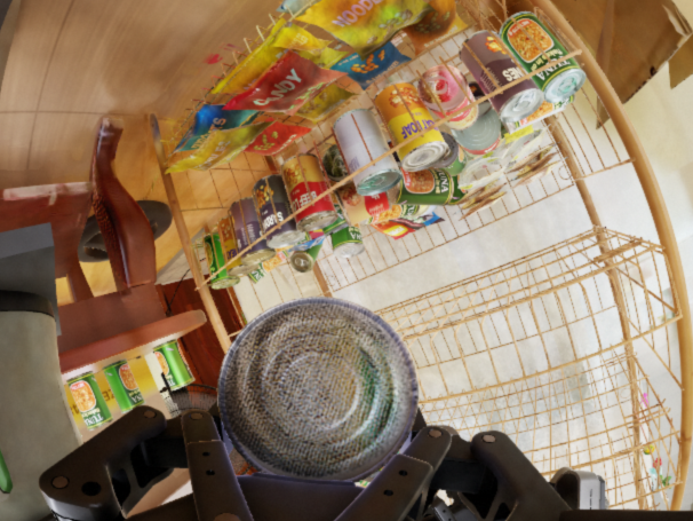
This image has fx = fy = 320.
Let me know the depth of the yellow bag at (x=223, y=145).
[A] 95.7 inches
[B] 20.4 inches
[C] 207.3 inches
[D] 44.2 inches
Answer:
B
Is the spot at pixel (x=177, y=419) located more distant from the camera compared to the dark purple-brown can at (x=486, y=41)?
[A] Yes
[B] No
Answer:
B
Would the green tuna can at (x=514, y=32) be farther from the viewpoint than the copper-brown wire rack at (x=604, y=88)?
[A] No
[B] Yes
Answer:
B
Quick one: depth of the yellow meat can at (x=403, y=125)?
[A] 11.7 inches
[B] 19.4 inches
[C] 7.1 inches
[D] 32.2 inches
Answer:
A
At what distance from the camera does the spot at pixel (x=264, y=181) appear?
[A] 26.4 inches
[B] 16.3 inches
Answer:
B
